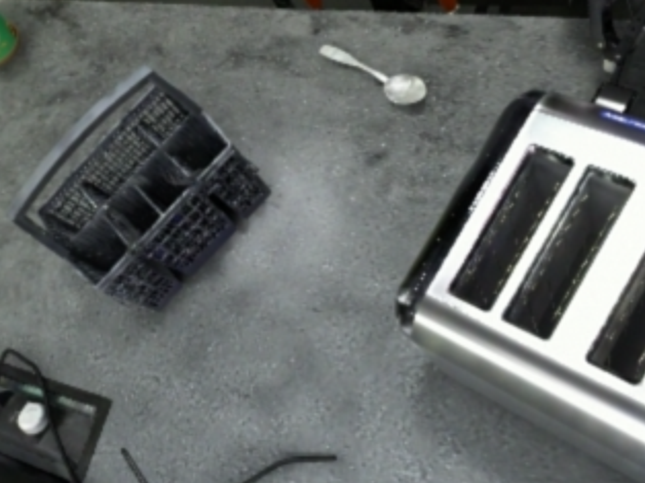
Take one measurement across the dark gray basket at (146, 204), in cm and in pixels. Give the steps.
Physical size ~ 23.1 cm
Edge pixels: (72, 266), (211, 119)
Size in pixels = sqrt((211 - 72)**2 + (266 - 119)**2) = 202 px
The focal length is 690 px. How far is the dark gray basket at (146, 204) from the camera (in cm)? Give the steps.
Distance = focal length * physical size / size in pixels = 690 * 23.1 / 202 = 78.9 cm
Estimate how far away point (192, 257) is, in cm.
83.1
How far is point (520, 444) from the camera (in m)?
0.66
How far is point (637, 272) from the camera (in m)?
0.50
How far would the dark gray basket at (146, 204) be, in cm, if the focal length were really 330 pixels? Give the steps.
Distance = focal length * physical size / size in pixels = 330 * 23.1 / 202 = 37.7 cm
